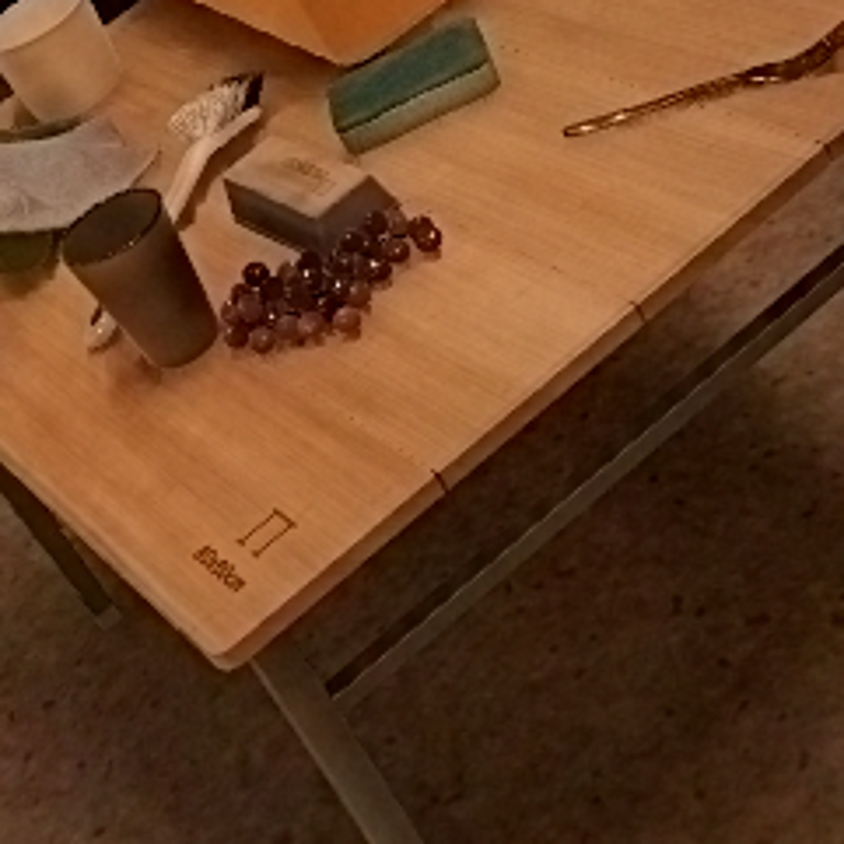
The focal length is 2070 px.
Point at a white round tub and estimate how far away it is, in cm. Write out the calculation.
Location: (47, 54)
Edges: (7, 80), (105, 27)
Size in pixels = sqrt((105 - 7)^2 + (80 - 27)^2) = 111 px
Actual size ≈ 9.0 cm
Distance = focal length * actual size / size in pixels = 2070 * 9.0 / 111 = 167.8 cm
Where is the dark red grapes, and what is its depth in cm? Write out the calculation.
Location: (292, 285)
Edges: (224, 330), (440, 237)
Size in pixels = sqrt((440 - 224)^2 + (330 - 237)^2) = 235 px
Actual size ≈ 14.4 cm
Distance = focal length * actual size / size in pixels = 2070 * 14.4 / 235 = 126.8 cm
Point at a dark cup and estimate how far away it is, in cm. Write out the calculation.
Location: (159, 274)
Edges: (92, 206), (213, 345)
Size in pixels = sqrt((213 - 92)^2 + (345 - 206)^2) = 184 px
Actual size ≈ 11.6 cm
Distance = focal length * actual size / size in pixels = 2070 * 11.6 / 184 = 130.5 cm
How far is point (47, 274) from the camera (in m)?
1.488
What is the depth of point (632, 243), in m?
1.174
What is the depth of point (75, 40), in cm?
165.1
